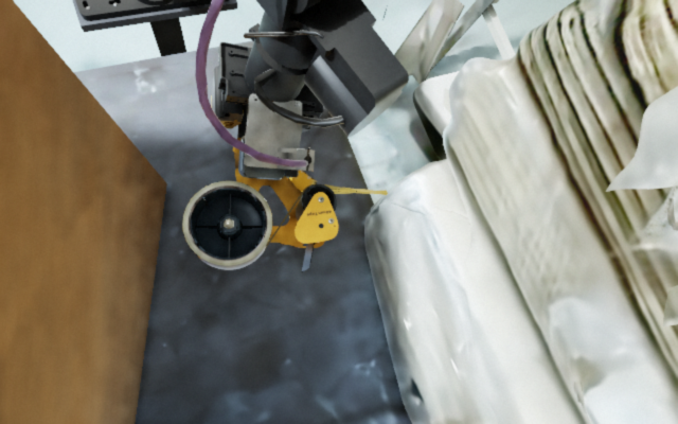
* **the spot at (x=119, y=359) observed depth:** 12.9 inches.
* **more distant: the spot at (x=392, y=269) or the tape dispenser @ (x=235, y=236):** The spot at (x=392, y=269).
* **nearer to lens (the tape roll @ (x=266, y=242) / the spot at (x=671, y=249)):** The spot at (x=671, y=249).
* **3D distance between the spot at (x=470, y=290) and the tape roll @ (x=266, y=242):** 9.2 inches.
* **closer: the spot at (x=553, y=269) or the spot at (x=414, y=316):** The spot at (x=553, y=269).
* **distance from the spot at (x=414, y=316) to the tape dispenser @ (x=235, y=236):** 9.2 inches.
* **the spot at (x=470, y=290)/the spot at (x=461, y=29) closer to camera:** The spot at (x=470, y=290).
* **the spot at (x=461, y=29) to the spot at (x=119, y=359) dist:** 52.2 inches.
